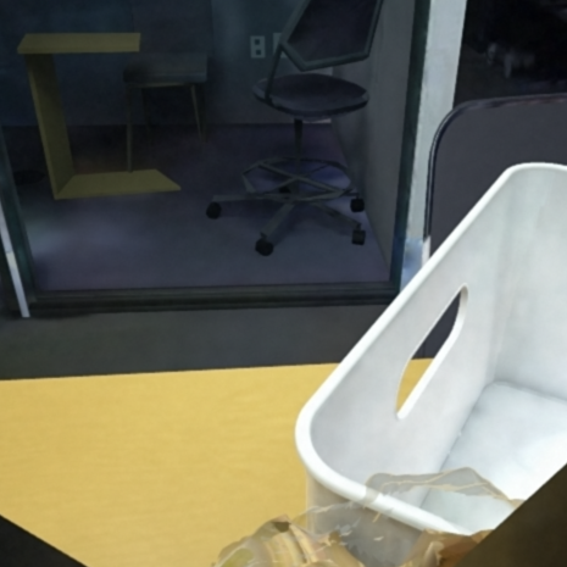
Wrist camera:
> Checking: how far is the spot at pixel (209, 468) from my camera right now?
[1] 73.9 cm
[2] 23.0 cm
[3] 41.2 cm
3
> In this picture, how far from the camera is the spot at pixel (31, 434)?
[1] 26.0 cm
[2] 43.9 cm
2
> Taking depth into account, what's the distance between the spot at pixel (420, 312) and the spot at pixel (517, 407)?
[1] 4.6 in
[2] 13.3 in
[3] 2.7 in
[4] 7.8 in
4
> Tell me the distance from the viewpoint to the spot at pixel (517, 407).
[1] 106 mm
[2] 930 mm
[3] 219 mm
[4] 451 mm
4
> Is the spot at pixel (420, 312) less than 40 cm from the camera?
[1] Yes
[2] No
1
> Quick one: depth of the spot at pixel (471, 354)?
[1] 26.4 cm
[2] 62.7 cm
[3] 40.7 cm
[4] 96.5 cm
3
